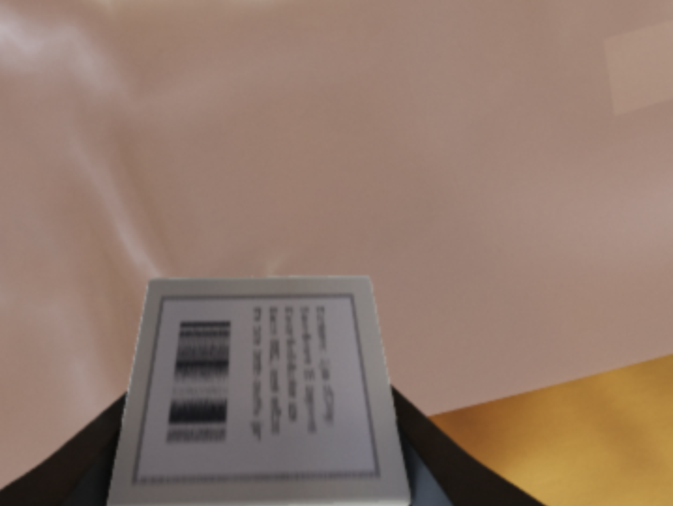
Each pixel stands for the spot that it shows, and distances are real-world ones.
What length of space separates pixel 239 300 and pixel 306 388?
2.2cm

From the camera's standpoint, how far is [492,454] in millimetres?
188

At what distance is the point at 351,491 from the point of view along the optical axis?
3.30 inches

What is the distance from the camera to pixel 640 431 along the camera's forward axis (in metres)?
0.19

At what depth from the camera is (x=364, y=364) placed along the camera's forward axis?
0.321 feet

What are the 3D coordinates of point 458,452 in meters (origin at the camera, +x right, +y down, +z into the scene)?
(0.016, 0.027, 0.082)

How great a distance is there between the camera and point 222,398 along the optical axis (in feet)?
0.30

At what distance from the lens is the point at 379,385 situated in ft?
0.31

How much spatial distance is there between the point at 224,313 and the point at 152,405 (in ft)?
0.07

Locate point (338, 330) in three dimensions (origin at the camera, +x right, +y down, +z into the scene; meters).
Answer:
(-0.001, 0.013, 0.102)

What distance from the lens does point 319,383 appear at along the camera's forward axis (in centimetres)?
9.4

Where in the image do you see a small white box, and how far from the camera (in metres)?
(254, 385), 0.093 metres

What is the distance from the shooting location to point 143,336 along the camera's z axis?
0.316 feet
